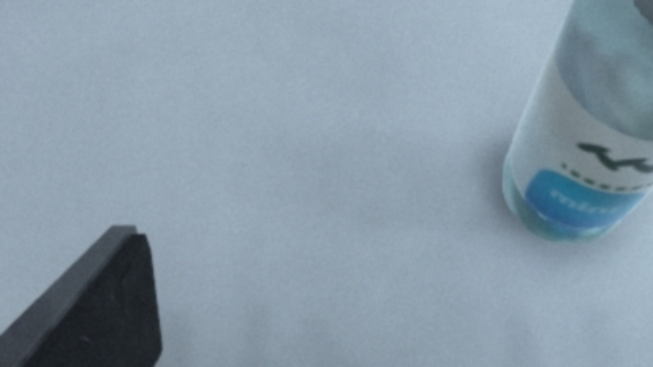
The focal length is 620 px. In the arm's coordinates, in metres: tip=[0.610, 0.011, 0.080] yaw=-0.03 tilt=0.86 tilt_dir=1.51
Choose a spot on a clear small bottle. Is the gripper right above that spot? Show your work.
Clear small bottle: pixel (571, 173)
Where the gripper would land: (398, 363)
Error right in the picture ≈ 0.042 m
Error up in the picture ≈ 0.038 m
Picture right, in the arm's axes = (cos(yaw), sin(yaw)) = (cos(-0.03), sin(-0.03)) = (1.000, -0.030)
Picture up, in the arm's axes = (-sin(yaw), cos(yaw)) = (0.030, 1.000)
Move = error right × picture right + error up × picture up = 0.042 × (1.000, -0.030) + 0.038 × (0.030, 1.000) = (0.043, 0.037) m
Goal = tip + move = (0.610, 0.011) + (0.043, 0.037) = (0.653, 0.048) m
Distance to move = √(0.043² + 0.037²) = 0.057 m
Lined up (within 0.02 m)? 0.057 ≥ 0.02, so no
